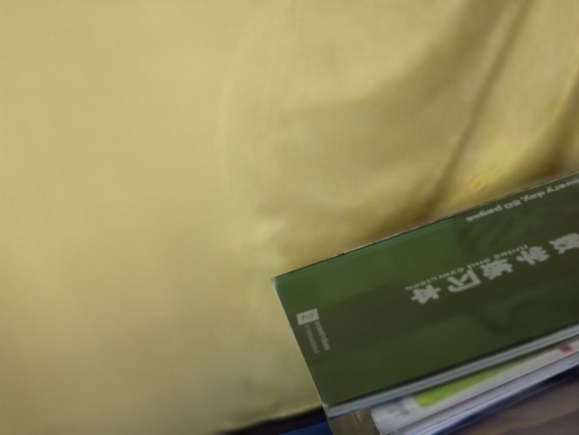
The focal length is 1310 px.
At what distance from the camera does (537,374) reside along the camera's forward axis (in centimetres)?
84.7

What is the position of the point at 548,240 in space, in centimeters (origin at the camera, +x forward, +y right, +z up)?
(93.3, 18.5, -1.6)

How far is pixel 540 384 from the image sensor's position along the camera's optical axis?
2.751 feet

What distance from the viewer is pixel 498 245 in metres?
0.948

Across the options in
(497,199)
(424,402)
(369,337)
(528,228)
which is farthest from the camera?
(497,199)

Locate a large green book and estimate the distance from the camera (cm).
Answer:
[455,322], 87.2 cm

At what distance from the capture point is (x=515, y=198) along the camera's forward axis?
1.006m

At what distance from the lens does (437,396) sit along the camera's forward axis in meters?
0.821

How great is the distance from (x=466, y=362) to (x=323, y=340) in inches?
4.48

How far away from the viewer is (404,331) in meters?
0.881

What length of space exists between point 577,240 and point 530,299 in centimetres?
7.7

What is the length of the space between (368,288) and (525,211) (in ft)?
0.450

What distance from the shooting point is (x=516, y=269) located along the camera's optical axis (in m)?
0.910

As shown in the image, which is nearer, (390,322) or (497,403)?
(497,403)

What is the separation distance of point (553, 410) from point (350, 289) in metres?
0.194

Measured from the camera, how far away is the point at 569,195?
98.5 centimetres

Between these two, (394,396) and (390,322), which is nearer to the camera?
(394,396)

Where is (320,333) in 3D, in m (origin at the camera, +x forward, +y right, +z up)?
(0.911, 0.022, -0.081)
